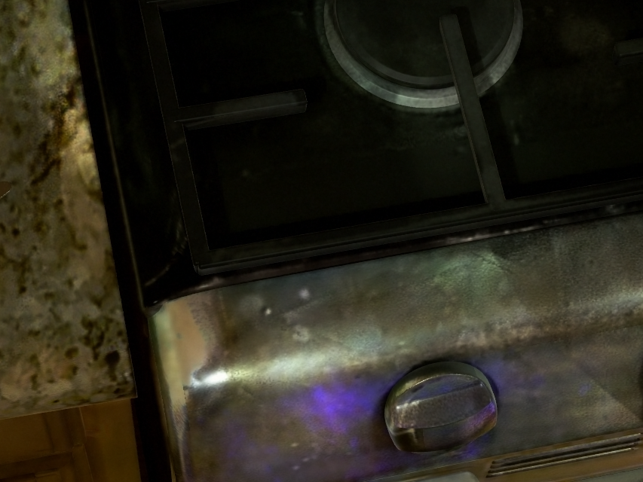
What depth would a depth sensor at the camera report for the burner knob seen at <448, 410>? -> Approx. 95 cm
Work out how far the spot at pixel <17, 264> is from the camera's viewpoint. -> Approx. 97 cm
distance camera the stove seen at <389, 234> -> Approx. 95 cm
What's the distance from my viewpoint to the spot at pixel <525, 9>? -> Approx. 106 cm
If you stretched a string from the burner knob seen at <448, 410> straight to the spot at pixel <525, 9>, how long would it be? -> Approx. 22 cm
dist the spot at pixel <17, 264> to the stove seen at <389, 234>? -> Approx. 17 cm
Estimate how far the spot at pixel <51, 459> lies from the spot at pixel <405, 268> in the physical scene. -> Approx. 30 cm
